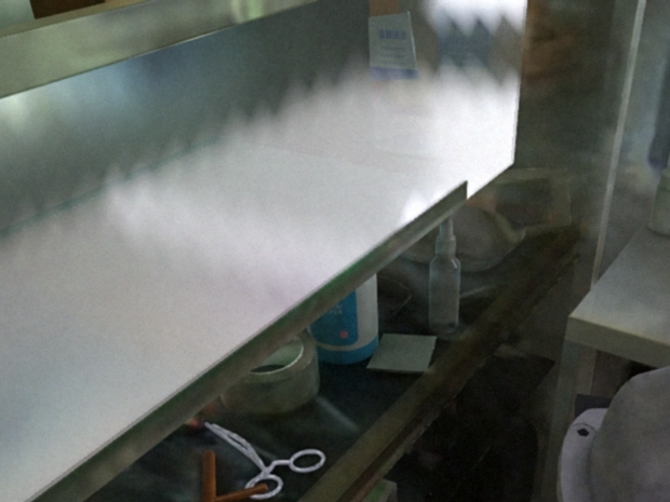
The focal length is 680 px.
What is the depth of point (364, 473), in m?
0.59
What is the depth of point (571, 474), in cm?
46.1
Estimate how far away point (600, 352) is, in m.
0.71
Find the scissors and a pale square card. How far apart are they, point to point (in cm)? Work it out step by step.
Scissors: pixel (219, 431), depth ≈ 64.8 cm
Pale square card: pixel (391, 360), depth ≈ 71.5 cm
Offset in the image plane ≈ 18.6 cm
Depth offset = 71.5 - 64.8 = 6.7 cm
Total distance = √(offset in the image plane² + depth offset²) = √(18.6² + 6.7²) = 19.8 cm
